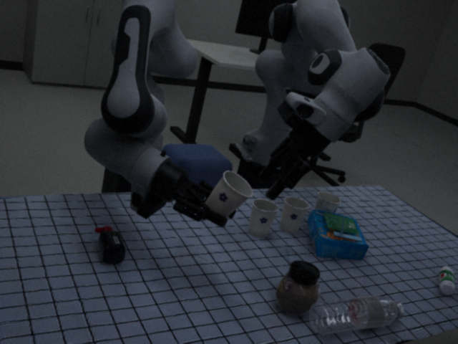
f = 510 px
### Looking at the picture, what's the actual width of the dark bottle located at [110, 240], in metres? Reply in plain English.
I'd say 0.054 meters.

### Do you think the clear plastic bottle located at [341, 310] or the paper cup located at [326, 203] is closer to the camera? Reply in plain English.
The clear plastic bottle is closer.

### Looking at the clear plastic bottle located at [341, 310], how wide is it, in metres? Reply in plain English.
I'd put it at 0.062 meters.

### Could you tell me how long the dark bottle located at [110, 240] is in the real world, in metres? Reply in plain English.
About 0.076 meters, I think.

### Compute the depth of the dark bottle located at [110, 240] in camera coordinates. I need it in metres. Reply in plain English.
Depth: 1.074 meters.

### From the camera, how far is the jar located at [288, 289], in metres? Reply in plain English.
Depth: 1.035 meters.

### I'd like to know the distance between the clear plastic bottle located at [341, 310] and the paper cup located at [326, 203]. I need it in metres. Reply in plain English.
Somewhere around 0.482 meters.

